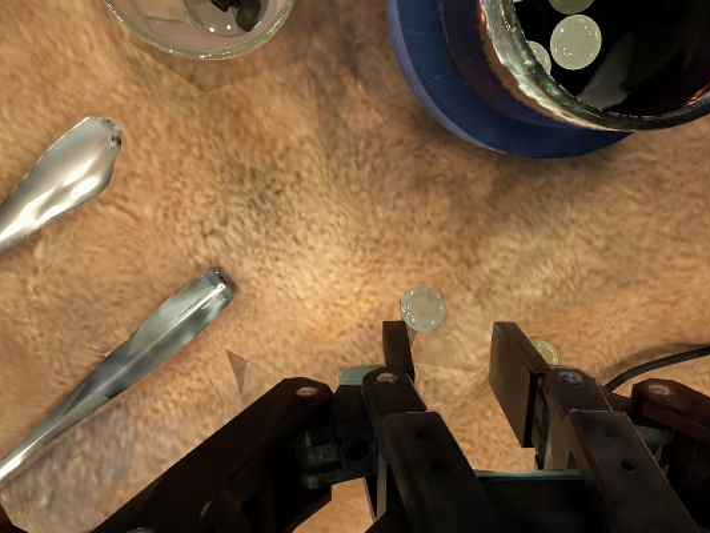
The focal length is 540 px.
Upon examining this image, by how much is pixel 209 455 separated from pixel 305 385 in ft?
0.10

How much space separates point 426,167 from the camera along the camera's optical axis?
0.685 ft

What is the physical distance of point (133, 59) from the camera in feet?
0.62

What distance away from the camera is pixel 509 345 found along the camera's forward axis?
150 millimetres

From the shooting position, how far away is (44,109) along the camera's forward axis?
0.648 feet

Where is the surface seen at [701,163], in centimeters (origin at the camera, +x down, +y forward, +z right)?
(-4.0, 20.3, 13.5)

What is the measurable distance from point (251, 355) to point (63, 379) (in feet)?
0.26

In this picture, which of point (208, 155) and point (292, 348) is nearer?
point (208, 155)

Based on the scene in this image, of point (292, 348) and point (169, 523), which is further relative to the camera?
point (292, 348)

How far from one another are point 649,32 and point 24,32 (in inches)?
8.14

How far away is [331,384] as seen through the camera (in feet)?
0.71

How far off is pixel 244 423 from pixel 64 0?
0.539 ft

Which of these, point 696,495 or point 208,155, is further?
point 208,155

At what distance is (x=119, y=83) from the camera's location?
7.65 inches

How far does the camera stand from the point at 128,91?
19.5 centimetres

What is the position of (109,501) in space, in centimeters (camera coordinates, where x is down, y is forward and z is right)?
(9.5, 22.4, -9.9)

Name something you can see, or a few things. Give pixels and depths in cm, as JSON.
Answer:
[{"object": "black cable", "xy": [677, 360], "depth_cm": 21.3}, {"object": "small glass bead", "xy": [420, 313], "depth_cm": 21.6}, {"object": "silver utensil", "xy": [140, 352], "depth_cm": 22.3}, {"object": "silver spoon", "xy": [44, 184], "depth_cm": 20.0}]

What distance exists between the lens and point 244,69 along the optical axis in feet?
0.65
